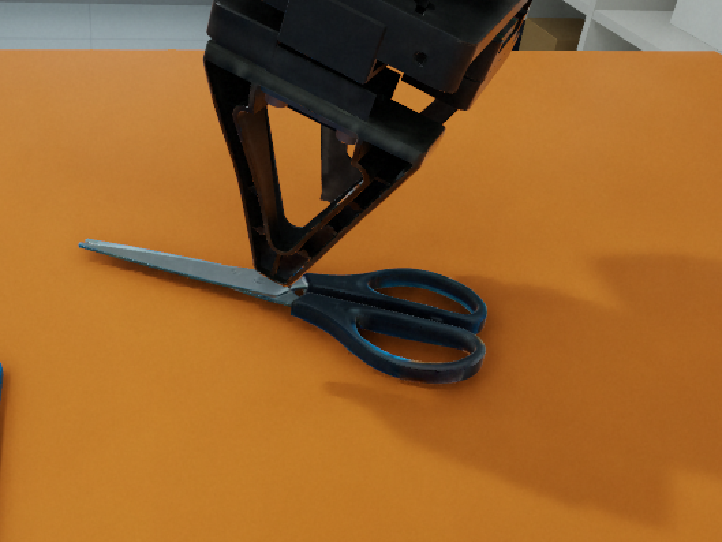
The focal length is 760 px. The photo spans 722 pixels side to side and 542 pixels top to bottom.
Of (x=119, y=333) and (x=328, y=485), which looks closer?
(x=328, y=485)

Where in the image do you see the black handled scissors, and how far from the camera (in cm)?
(347,310), 28.4 cm

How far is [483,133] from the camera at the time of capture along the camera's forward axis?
0.451 metres

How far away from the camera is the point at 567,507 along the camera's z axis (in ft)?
0.766

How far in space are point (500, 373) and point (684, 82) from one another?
38.3cm

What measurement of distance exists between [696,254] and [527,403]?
0.493ft

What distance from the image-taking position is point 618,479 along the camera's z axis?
9.64 inches

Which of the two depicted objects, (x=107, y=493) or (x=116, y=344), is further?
(x=116, y=344)

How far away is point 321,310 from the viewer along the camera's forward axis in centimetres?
28.3

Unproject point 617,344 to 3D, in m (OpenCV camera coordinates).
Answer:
(0.101, 0.029, 0.302)

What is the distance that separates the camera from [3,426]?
23.3 cm

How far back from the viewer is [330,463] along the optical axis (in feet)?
0.776

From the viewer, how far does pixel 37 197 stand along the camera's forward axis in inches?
13.37

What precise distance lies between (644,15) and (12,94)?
152.0 centimetres

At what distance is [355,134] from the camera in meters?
0.187

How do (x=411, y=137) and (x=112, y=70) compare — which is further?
(x=112, y=70)

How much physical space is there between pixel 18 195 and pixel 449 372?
210 millimetres

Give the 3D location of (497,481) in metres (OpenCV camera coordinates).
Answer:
(0.043, 0.066, 0.239)
